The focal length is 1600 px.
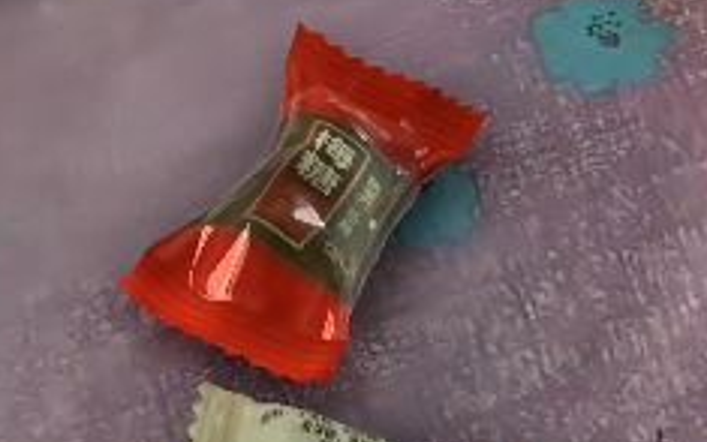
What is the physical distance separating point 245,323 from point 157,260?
1.9 centimetres

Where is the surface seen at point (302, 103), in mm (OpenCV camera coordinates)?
(-9, -20, 269)

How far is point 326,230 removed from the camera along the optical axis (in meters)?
0.254

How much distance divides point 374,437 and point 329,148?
0.048 metres

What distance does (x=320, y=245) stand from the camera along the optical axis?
0.253 m

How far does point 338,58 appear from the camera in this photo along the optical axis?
280 millimetres

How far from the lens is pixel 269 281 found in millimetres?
253

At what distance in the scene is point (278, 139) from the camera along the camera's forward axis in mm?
271

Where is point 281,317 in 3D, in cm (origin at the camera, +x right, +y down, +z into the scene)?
(-1.2, 1.5, 25.4)

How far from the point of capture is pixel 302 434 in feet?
0.793

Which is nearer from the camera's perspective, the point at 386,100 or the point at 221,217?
the point at 221,217

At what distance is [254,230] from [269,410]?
0.029m

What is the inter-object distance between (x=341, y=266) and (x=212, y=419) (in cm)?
3.2

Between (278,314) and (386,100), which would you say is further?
(386,100)

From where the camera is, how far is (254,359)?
9.91 inches

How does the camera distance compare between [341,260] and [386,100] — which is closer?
[341,260]

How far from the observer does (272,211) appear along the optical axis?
0.253 m

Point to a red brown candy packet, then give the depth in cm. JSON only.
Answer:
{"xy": [365, 124], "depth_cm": 26.6}
